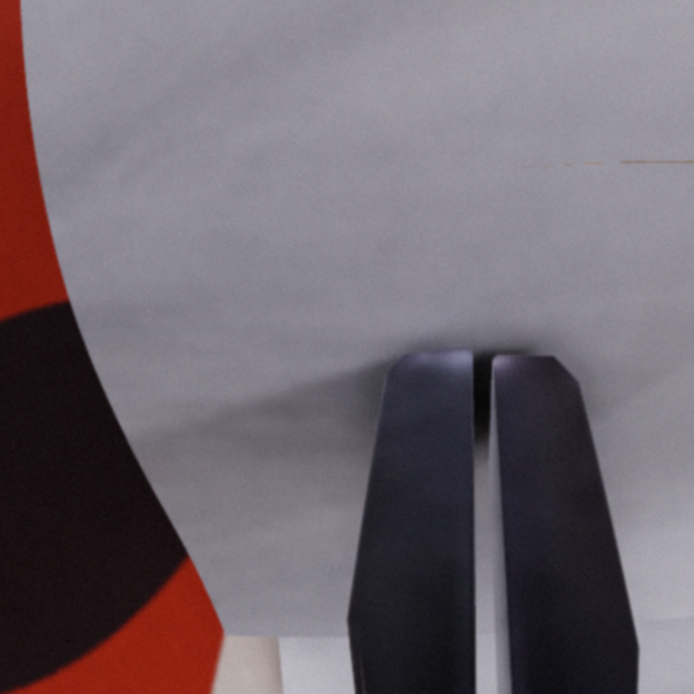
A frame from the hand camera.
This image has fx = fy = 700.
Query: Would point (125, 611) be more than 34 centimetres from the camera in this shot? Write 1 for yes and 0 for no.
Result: 0
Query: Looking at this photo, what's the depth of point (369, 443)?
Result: Roughly 8.5 centimetres
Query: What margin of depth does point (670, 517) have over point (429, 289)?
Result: Roughly 2.6 centimetres
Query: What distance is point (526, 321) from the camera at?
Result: Roughly 7.6 centimetres
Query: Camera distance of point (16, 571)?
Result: Roughly 17.1 centimetres
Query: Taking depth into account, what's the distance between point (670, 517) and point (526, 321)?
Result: Roughly 4.7 centimetres
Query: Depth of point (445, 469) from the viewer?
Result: Roughly 6.0 centimetres
